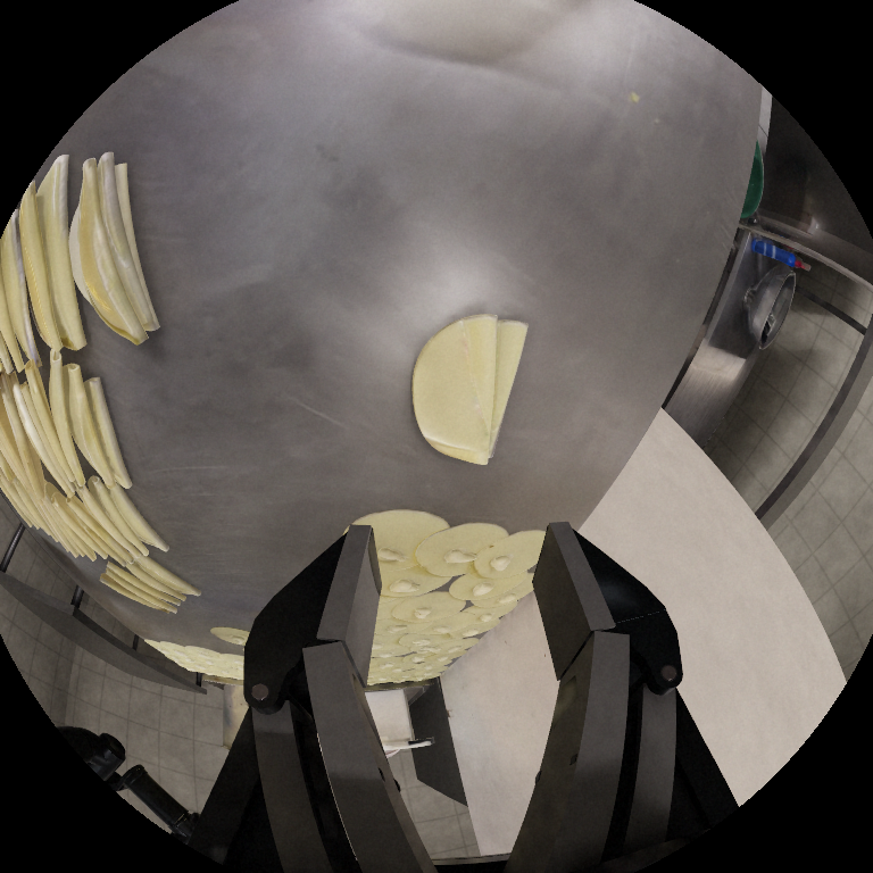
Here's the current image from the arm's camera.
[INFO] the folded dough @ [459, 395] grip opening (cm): 4
